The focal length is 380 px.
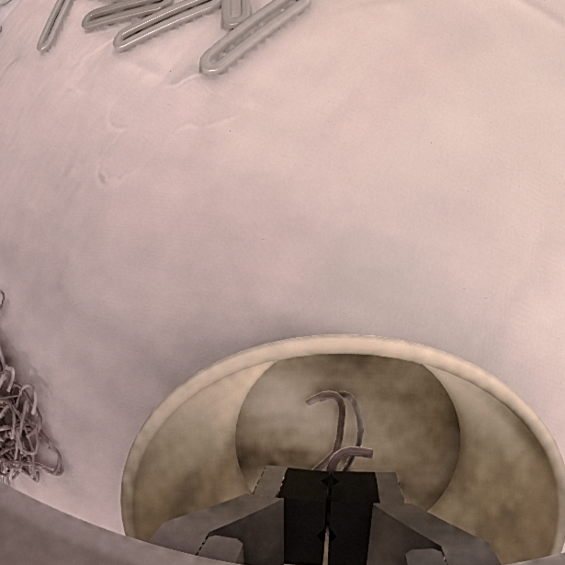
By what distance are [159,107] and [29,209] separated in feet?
0.274

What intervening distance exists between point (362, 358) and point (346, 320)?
0.59 inches

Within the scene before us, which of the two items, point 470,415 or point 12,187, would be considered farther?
point 12,187

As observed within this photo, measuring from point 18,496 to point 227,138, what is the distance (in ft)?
0.436

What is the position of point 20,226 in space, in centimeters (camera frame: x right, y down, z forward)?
(-13.4, -2.6, 15.9)

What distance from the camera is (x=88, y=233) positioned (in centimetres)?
15.0

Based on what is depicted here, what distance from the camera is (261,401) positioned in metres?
0.126

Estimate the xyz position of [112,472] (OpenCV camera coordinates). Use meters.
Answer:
(-0.079, 0.085, 0.145)

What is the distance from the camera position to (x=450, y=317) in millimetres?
122

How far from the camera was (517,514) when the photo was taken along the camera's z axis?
0.223 feet

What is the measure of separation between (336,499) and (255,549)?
1.9 centimetres

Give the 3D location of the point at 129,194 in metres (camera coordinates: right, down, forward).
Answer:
(-0.064, -0.036, 0.146)

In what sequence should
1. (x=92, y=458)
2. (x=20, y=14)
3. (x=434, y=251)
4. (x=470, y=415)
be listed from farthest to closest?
(x=20, y=14), (x=92, y=458), (x=434, y=251), (x=470, y=415)

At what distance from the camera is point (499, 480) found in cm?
8.1

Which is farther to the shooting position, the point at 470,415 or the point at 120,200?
the point at 120,200

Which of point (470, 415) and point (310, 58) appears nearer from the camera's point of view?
point (470, 415)

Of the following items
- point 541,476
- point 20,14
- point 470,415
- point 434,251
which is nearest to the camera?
point 541,476

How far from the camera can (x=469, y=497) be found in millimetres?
96

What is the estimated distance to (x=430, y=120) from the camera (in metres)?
0.125

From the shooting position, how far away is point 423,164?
0.410ft

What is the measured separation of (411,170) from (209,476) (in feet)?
0.406

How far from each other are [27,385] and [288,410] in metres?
0.128

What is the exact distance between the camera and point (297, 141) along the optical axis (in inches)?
5.28
